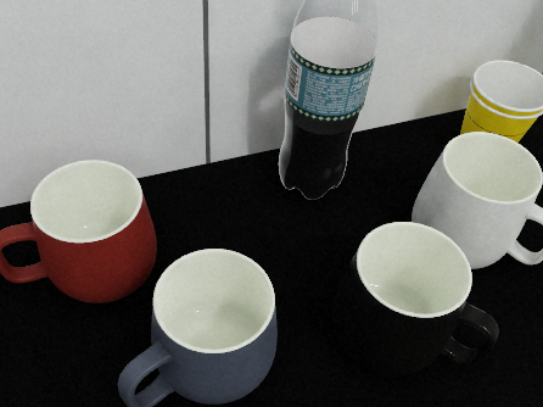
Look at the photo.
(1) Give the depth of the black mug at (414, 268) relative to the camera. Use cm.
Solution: 48.1
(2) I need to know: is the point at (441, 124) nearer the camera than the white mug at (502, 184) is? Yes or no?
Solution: no
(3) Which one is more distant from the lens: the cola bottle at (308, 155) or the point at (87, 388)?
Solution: cola bottle at (308, 155)
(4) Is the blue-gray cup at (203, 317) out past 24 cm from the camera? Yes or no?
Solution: yes
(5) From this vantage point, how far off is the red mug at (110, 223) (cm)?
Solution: 52.2
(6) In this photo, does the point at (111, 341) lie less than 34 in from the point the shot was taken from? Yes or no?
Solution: yes
